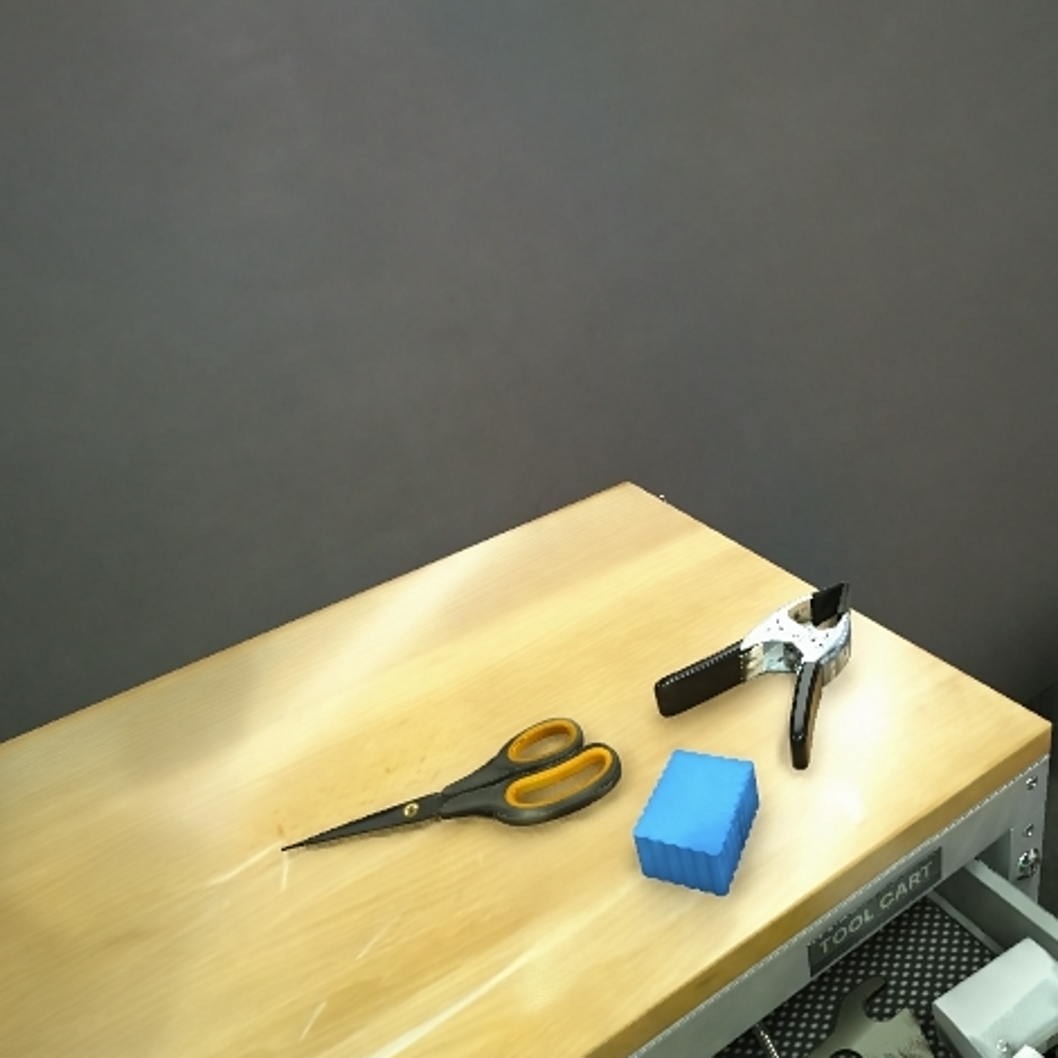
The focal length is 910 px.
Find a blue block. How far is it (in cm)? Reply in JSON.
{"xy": [716, 791], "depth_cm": 45.5}
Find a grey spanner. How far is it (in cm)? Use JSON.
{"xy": [876, 1054], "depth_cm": 47.8}
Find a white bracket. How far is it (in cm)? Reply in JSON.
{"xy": [982, 1027], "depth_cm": 45.0}
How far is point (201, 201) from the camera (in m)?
0.767
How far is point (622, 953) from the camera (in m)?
0.417
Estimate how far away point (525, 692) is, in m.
0.596
